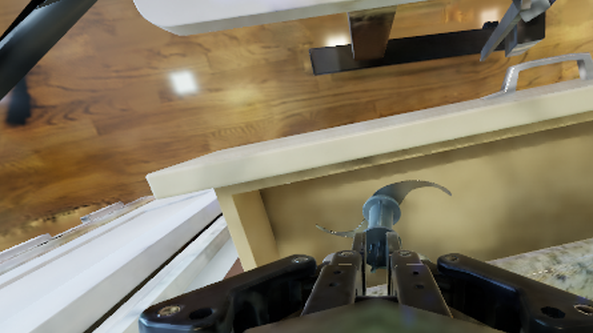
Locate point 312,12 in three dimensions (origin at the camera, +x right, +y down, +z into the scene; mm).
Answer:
(16, -97, 211)

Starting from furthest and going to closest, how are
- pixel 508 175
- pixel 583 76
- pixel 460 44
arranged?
pixel 460 44 > pixel 508 175 > pixel 583 76

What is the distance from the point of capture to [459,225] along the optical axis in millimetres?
305

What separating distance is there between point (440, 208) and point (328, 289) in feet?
0.891

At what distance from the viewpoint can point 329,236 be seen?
0.331 metres

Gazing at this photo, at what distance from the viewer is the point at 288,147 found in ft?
0.740

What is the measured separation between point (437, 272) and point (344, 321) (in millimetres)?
91

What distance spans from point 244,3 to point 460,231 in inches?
11.45

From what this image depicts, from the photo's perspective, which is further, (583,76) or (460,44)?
(460,44)

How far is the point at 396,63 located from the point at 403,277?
36.93 inches

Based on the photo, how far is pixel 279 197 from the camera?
0.332m

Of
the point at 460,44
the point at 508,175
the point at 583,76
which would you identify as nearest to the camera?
the point at 583,76

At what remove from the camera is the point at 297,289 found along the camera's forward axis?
4.58 inches

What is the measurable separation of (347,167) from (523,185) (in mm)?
215

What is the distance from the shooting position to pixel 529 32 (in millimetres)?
148

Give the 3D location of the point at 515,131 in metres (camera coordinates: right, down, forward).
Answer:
(0.183, -0.030, 0.217)

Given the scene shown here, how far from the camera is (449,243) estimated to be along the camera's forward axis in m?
0.310

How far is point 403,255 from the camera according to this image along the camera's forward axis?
4.48 inches

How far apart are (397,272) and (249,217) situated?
21.2 centimetres

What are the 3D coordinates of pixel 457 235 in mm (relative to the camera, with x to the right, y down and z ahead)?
(189, 80, 307)

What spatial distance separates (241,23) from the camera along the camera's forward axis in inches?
8.68

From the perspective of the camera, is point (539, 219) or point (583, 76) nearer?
point (583, 76)
